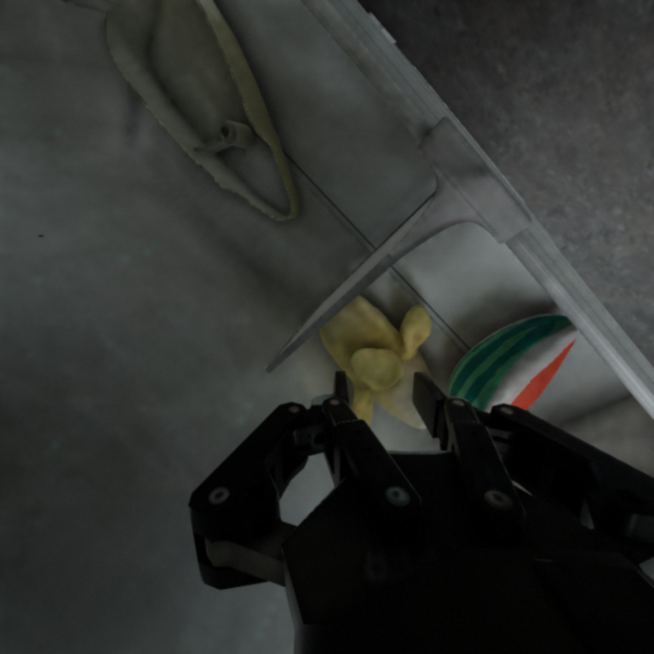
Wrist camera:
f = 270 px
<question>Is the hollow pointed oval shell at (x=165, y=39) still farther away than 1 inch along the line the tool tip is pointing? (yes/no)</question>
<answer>Yes.</answer>
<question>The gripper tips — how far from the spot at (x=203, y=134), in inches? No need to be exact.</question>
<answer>About 9 inches straight-line.</answer>
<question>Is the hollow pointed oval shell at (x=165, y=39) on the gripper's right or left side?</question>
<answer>Hmm, left.</answer>
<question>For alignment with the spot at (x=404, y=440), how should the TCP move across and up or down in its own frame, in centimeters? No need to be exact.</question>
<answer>The alignment correction needed for the spot at (x=404, y=440) in the gripper's frame is 4 centimeters right and 9 centimeters down.</answer>
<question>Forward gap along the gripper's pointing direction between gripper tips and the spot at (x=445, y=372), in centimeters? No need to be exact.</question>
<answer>Approximately 6 centimeters.</answer>
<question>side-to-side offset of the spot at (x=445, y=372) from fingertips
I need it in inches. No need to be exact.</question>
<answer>It's 3 inches right.</answer>
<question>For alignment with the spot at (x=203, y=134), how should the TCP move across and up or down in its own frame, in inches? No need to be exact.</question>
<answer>To center the spot at (x=203, y=134) on the tool axis, the gripper moves 5 inches left and 7 inches up.</answer>
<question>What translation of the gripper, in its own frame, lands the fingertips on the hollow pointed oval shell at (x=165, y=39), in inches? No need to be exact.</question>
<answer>It's 5 inches left, 8 inches up and 2 inches forward.</answer>
